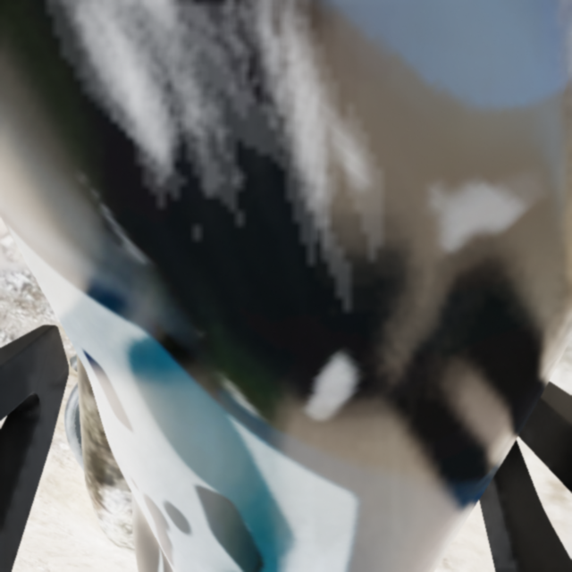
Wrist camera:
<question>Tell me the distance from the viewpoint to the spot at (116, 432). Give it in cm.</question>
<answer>10.9 cm</answer>
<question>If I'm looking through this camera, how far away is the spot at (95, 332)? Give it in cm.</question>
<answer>7.3 cm</answer>
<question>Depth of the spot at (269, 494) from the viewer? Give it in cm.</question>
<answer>7.8 cm</answer>
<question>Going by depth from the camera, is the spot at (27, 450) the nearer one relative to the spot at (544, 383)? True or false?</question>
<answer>False</answer>
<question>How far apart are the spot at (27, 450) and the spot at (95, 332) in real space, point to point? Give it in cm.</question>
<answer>4.4 cm</answer>
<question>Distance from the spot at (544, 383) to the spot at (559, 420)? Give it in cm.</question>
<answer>1.2 cm</answer>
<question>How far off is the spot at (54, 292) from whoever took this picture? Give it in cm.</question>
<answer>7.8 cm</answer>
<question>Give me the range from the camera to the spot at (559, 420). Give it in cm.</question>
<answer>8.0 cm</answer>
